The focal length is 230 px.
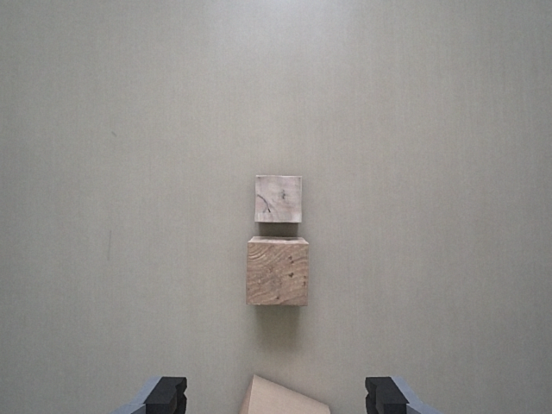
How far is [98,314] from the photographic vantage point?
23.5 cm

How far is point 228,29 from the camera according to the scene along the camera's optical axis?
244 mm

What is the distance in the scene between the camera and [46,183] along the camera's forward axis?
0.240m

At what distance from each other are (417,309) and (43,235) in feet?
1.267

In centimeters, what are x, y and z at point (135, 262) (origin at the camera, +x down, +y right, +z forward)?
(5.7, -14.3, 23.7)

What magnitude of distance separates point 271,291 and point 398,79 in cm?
24.5

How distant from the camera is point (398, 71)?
0.241 meters

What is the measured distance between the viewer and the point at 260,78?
242 millimetres

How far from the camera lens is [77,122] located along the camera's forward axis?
0.242m

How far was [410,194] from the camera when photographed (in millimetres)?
237

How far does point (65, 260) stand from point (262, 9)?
331 mm

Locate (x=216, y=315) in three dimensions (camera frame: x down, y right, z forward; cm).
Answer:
(10.9, -6.0, 23.4)

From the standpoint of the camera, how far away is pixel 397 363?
23.1 centimetres

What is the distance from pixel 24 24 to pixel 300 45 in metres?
0.293
